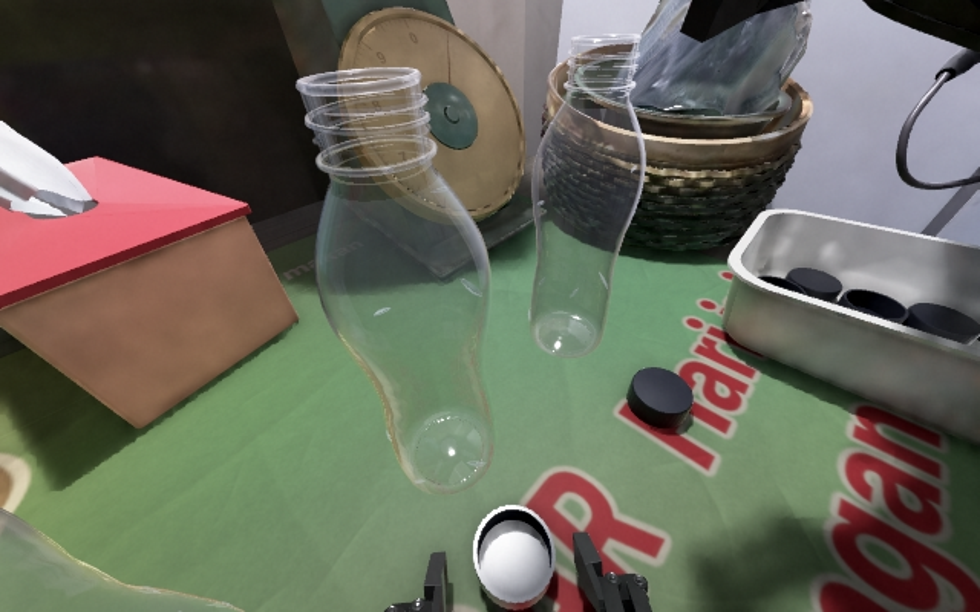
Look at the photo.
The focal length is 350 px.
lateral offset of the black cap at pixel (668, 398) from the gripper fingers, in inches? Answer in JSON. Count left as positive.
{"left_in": -4}
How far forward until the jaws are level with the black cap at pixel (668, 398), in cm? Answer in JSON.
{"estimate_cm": 6}
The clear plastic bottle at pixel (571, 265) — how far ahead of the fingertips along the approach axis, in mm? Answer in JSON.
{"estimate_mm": 62}
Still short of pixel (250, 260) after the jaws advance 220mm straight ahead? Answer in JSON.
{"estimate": false}
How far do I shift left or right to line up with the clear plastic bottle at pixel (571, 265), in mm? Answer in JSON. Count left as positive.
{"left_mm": -45}
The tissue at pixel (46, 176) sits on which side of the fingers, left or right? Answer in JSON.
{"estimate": "left"}
